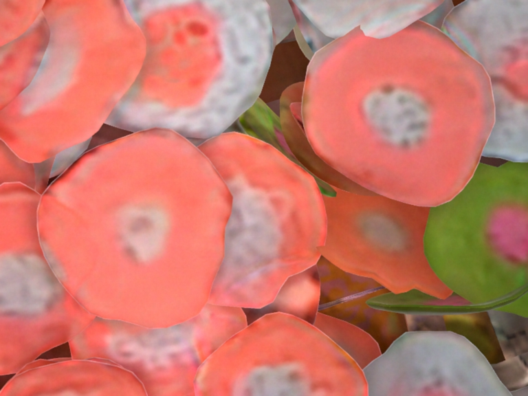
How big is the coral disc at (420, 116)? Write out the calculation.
Real size ≈ 7.1 cm
Opposite edges: (309, 61), (483, 148)
Size in the image = √((483 − 309)² + (148 − 61)²) = 195 px
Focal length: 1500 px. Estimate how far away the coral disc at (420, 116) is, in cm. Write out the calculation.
Distance from the camera = focal length × real size ÷ size in the image = 1500 × 7.1 ÷ 195 = 54.6 cm
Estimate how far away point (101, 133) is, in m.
0.600
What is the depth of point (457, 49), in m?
0.549
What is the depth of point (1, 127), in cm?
57.6
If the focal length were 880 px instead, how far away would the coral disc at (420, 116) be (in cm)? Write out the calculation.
Distance from the camera = focal length × real size ÷ size in the image = 880 × 7.1 ÷ 195 = 32.0 cm
